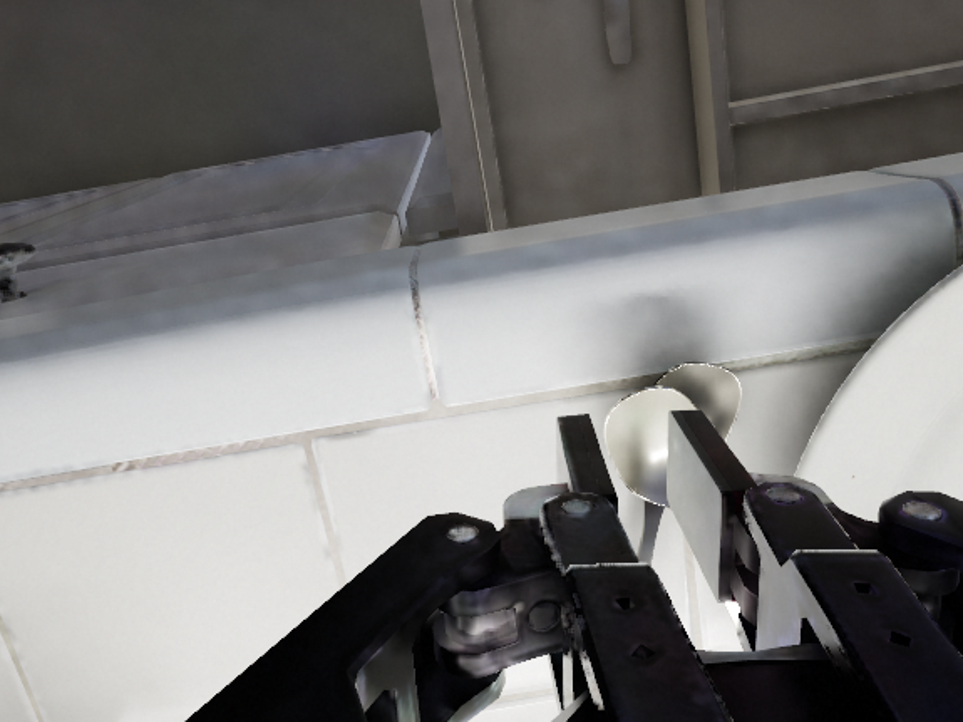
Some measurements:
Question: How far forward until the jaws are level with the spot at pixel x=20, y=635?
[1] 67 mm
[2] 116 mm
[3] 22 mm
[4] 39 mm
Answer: [1]

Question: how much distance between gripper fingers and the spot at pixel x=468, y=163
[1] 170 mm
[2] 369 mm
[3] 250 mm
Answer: [1]

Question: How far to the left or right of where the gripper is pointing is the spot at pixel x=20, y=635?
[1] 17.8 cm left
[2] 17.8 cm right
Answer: [1]

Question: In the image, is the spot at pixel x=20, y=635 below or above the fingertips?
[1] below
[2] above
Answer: [1]

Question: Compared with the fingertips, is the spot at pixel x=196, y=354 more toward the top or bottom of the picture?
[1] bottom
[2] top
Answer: [2]

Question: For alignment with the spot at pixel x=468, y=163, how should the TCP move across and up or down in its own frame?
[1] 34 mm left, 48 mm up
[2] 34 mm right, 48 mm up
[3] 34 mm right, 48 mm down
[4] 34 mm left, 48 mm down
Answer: [1]

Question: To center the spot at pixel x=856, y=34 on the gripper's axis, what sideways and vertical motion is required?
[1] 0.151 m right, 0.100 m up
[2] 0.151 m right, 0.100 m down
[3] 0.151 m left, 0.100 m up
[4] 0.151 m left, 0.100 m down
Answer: [1]

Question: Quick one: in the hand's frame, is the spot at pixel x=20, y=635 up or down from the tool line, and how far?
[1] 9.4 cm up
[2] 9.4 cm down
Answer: [2]

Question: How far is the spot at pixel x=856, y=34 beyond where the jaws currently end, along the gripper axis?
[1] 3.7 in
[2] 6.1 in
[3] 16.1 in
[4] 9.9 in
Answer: [4]

